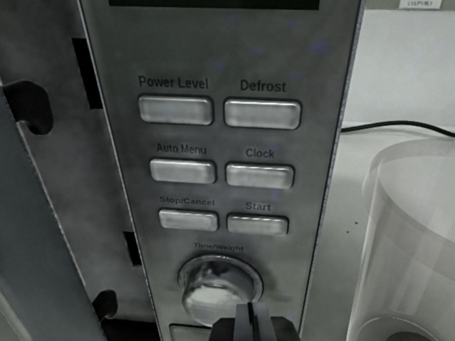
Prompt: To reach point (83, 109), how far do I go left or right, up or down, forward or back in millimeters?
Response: left: 67; up: 79; forward: 24

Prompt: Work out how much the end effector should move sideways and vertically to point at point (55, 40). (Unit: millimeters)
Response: left: 70; up: 100

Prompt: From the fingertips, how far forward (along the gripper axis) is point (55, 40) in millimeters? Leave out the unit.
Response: 11

